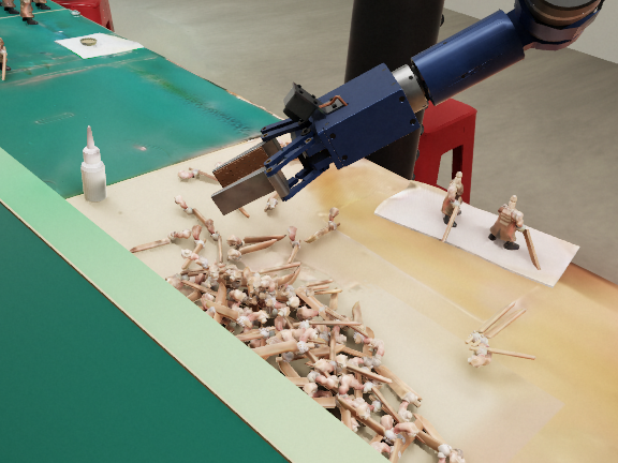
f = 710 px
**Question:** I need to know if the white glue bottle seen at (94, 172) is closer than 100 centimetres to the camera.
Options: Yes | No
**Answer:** Yes

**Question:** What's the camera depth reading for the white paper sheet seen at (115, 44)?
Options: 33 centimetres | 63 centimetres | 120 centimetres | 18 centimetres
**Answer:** 120 centimetres

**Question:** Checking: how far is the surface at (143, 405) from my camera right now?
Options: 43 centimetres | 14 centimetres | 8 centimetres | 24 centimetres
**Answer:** 43 centimetres

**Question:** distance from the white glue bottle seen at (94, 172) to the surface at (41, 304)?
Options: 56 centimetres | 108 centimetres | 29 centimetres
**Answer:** 29 centimetres

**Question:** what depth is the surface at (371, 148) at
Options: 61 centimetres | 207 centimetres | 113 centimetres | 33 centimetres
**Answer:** 61 centimetres

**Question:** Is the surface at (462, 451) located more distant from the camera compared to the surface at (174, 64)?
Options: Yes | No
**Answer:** No

